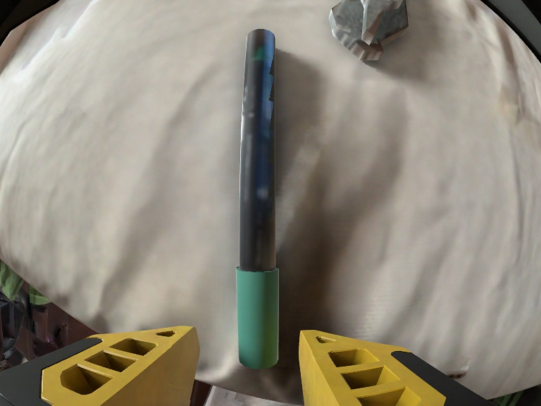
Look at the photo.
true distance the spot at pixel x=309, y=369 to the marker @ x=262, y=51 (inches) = 5
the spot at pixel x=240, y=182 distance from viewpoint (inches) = 3
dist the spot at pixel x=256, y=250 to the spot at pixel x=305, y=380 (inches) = 2
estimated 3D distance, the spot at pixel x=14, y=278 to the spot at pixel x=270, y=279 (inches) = 27
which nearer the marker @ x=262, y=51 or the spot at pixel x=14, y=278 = marker @ x=262, y=51
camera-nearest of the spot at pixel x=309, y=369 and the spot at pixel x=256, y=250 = spot at pixel x=309, y=369
